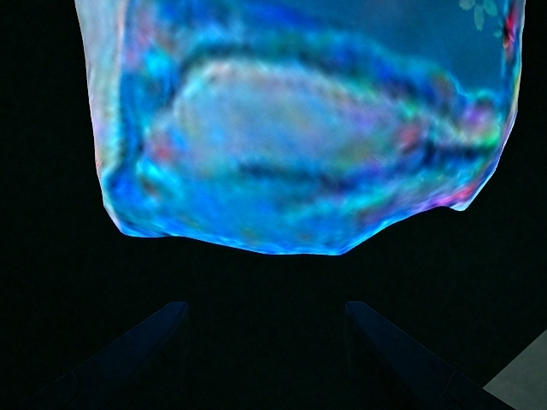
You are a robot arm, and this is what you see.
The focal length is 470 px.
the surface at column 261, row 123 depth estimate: 12.2 centimetres.
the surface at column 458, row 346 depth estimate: 20.8 centimetres.
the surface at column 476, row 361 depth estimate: 21.2 centimetres.
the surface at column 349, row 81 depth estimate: 11.8 centimetres.
